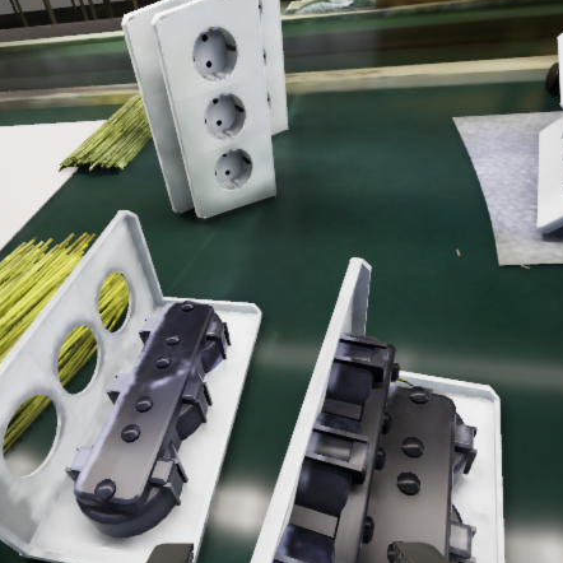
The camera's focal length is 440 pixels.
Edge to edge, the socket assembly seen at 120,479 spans 12.1 centimeters.
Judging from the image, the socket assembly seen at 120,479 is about 18.9 centimeters long.
